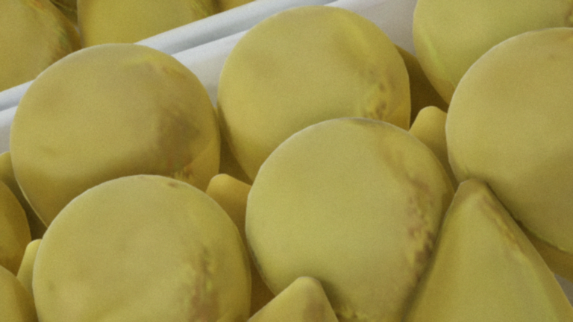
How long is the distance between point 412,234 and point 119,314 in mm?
79

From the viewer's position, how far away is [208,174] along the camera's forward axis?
470 mm

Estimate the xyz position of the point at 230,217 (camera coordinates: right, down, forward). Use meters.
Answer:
(-0.016, 0.016, 0.454)

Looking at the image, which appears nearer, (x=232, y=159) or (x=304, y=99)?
(x=304, y=99)

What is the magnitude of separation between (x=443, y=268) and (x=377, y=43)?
0.090 metres

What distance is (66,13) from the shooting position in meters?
0.671

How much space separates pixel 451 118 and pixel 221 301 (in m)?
0.080

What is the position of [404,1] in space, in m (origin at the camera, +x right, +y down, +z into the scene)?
(0.041, -0.056, 0.542)

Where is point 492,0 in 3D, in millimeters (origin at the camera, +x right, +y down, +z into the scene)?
(62, -48, 465)

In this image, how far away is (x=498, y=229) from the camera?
0.407m

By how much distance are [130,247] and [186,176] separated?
0.197ft

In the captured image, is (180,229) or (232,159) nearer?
(180,229)

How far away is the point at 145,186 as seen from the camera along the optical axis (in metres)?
0.420

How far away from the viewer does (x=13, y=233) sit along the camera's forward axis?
47.4cm

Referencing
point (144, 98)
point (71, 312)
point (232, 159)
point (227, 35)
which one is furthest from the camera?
point (227, 35)

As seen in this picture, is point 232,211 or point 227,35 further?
point 227,35

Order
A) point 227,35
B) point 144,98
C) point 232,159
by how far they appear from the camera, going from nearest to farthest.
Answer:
1. point 144,98
2. point 232,159
3. point 227,35

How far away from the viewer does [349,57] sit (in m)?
0.461

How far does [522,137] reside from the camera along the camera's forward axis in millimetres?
405

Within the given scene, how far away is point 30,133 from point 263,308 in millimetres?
97

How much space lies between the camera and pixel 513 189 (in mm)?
410

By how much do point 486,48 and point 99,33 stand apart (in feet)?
0.708

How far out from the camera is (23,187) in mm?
467
